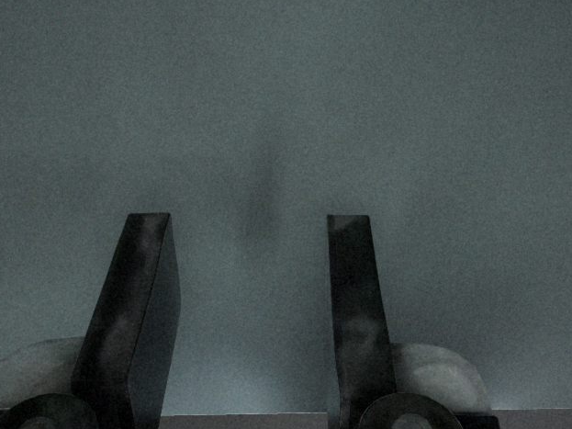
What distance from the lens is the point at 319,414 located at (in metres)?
0.381

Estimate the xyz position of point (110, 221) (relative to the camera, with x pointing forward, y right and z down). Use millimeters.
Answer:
(139, -36, 2)

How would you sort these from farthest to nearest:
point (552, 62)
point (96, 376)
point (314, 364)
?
1. point (314, 364)
2. point (552, 62)
3. point (96, 376)

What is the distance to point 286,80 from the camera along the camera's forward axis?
0.391 ft

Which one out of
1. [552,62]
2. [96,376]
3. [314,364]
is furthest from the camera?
[314,364]

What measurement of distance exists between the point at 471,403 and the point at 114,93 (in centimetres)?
8.1

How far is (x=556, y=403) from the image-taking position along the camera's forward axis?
0.159m

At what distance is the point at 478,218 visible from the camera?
0.132 metres

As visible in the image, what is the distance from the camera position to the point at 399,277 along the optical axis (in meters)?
0.142

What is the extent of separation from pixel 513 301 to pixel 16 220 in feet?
0.347

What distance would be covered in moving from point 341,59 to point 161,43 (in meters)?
0.031

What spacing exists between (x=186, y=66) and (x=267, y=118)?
0.017m

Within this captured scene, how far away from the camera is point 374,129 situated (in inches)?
4.85

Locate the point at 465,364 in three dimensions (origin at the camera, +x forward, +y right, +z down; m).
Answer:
(0.087, 0.023, 0.019)

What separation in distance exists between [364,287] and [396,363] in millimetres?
12

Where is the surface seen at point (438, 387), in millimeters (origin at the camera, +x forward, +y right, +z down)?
(84, 19, 21)

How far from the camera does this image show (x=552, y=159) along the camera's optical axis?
0.124 metres

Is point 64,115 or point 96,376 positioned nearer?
point 96,376

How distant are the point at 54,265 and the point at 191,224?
3.3 cm

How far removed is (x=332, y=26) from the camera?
113 mm

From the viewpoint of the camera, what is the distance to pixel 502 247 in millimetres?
135

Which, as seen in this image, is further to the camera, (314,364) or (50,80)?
(314,364)
